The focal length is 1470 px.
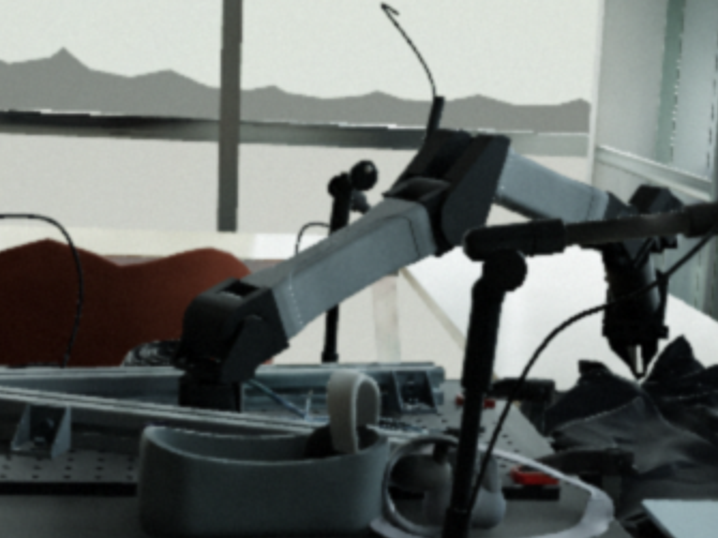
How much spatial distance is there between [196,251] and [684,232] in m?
1.478

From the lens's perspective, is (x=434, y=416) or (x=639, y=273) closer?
(x=434, y=416)

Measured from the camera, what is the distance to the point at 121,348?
2483mm

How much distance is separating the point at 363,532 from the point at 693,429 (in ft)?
2.032

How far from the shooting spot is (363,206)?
1723mm

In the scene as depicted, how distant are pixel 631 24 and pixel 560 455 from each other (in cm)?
242.2

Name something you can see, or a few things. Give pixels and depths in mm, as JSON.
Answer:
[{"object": "grey container", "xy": [350, 466], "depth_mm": 1117}]

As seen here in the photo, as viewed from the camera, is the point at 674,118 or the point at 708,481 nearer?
the point at 708,481

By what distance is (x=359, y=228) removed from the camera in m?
1.431

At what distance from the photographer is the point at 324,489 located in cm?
111.6

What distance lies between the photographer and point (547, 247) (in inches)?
42.14

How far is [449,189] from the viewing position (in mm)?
1453

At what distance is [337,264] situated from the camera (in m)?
1.400

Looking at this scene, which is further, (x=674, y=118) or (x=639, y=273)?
(x=674, y=118)

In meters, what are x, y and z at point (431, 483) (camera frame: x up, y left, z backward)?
(-0.169, -0.058, -1.154)

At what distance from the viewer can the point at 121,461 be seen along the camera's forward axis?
126.8 cm

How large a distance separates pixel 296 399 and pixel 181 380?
0.157m

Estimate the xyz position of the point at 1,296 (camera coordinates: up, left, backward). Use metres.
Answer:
(-0.047, 0.589, -2.461)
